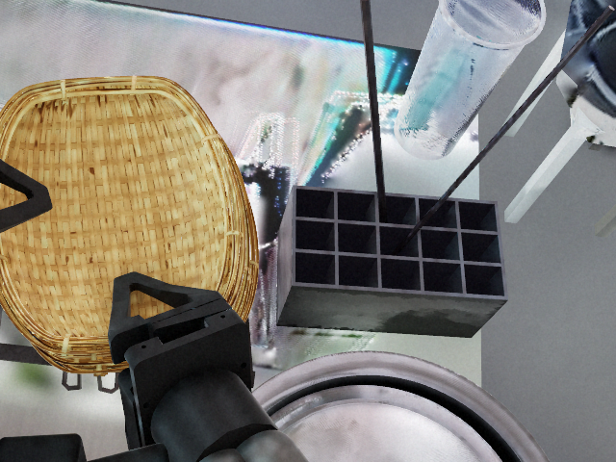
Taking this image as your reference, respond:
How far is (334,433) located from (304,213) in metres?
0.221

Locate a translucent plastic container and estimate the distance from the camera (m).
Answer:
(430, 111), 0.808 m

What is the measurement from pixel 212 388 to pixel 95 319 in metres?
0.102

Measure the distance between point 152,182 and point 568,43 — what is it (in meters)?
1.140

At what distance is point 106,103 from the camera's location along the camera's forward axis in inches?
22.23

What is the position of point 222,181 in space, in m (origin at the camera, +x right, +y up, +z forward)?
(-0.054, 0.032, 0.555)

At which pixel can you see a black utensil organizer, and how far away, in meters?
(442, 298), 0.718 meters

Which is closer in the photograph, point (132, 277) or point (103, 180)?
point (132, 277)

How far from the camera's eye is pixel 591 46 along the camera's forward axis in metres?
1.510

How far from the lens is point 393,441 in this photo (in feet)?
2.056

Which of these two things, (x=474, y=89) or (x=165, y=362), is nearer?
(x=165, y=362)

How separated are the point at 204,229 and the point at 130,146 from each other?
7.7 centimetres

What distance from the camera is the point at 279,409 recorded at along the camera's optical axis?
2.129 ft

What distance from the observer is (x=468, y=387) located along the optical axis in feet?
2.164

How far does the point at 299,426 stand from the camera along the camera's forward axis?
0.629 meters

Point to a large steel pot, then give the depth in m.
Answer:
[332, 396], 0.650 m

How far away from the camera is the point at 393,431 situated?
2.075 ft

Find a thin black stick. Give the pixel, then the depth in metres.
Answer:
[449, 192], 0.698 metres

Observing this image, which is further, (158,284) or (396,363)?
(396,363)

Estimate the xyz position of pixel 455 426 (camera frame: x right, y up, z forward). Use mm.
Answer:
(111, -147, 656)

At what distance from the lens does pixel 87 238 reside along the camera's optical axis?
0.552 meters
